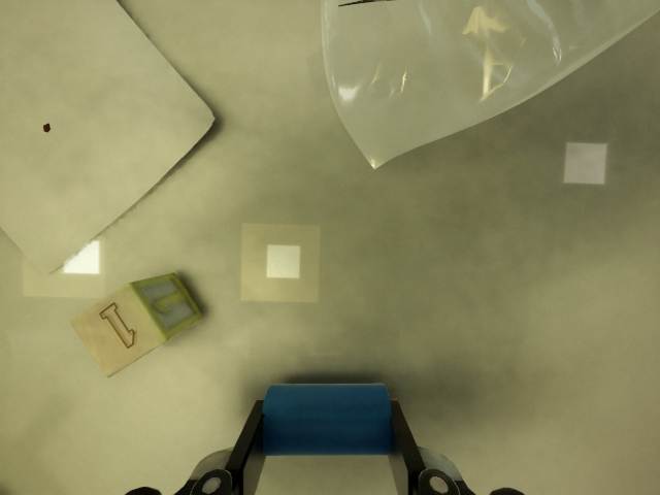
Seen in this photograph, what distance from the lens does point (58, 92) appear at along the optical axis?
0.125 metres

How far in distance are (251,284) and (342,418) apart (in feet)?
0.257

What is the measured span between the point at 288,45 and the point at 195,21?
0.050 m

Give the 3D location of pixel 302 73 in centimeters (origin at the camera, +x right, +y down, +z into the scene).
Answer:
(-1.5, -9.3, 12.8)

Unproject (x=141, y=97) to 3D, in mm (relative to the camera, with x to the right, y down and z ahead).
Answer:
(-98, -78, 125)

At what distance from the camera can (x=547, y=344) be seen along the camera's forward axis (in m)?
0.135

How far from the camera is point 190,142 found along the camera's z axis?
12.3 cm

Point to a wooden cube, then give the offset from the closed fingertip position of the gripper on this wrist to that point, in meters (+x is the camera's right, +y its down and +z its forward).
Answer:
(165, 311), offset (-0.073, -0.056, -0.015)

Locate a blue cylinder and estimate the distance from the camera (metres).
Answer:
(324,406), 0.110 metres

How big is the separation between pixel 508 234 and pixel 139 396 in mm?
223

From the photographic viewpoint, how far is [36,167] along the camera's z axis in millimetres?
126

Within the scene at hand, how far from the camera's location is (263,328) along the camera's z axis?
13.2 cm

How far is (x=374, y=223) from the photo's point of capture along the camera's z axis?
0.431 ft

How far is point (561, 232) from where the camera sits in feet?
0.438

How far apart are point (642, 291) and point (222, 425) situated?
0.248 meters

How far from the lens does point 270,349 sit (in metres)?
0.133
